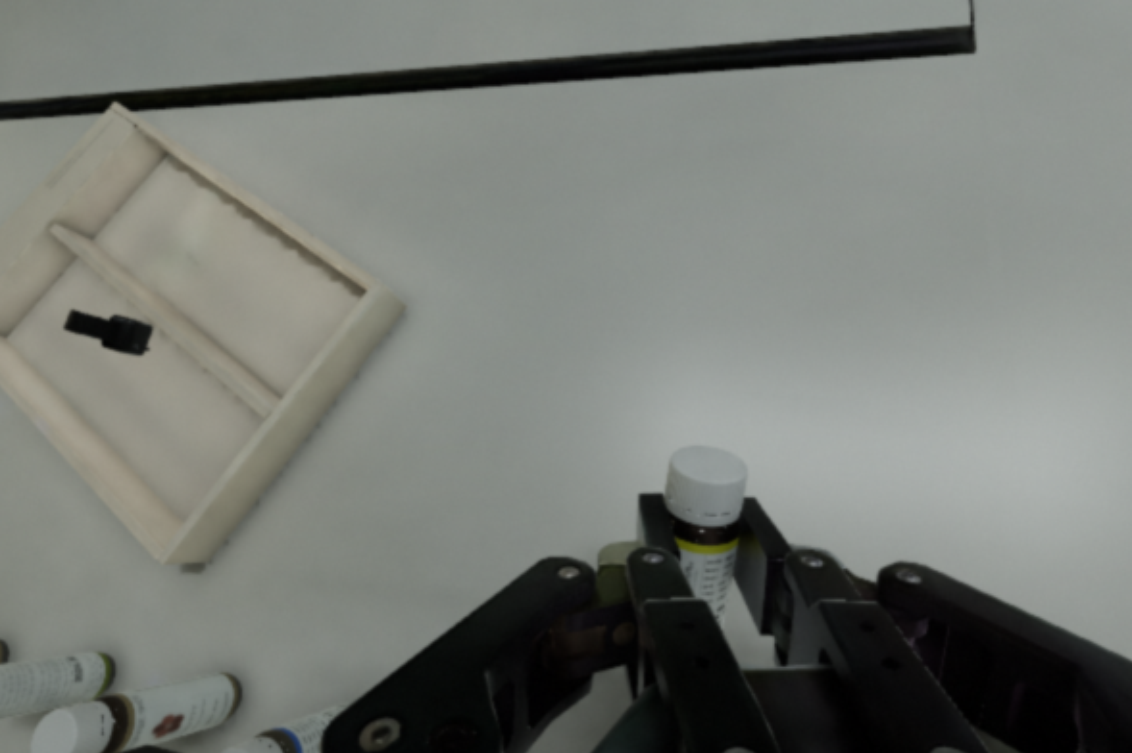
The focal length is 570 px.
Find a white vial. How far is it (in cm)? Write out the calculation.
Pixel: (175, 713)
Edges: (113, 724), (241, 689)
Apparent size = √((241 − 113)² + (724 − 689)²) = 133 px
Real size ≈ 5.9 cm
Distance from the camera = focal length × real size / apparent size = 570 × 5.9 / 133 = 25.3 cm
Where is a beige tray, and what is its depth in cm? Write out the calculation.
Pixel: (241, 285)
Edges: (57, 449), (255, 196)
Apparent size = √((255 − 57)² + (449 − 196)²) = 321 px
Real size ≈ 18.4 cm
Distance from the camera = focal length × real size / apparent size = 570 × 18.4 / 321 = 32.7 cm
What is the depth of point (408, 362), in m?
0.323
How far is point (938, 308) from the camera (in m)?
0.273
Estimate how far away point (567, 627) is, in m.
0.112
